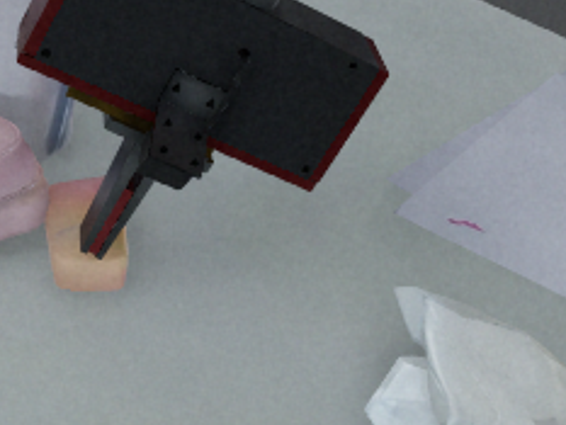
estimated depth of the paper sheets at (535, 197): 80 cm
straight-line distance the paper sheets at (535, 197) to the crumpled white tissue at (528, 392): 22 cm
estimated 3D distance, point (324, 120) to point (161, 144): 8 cm
point (217, 37) distance from point (538, 418): 22 cm
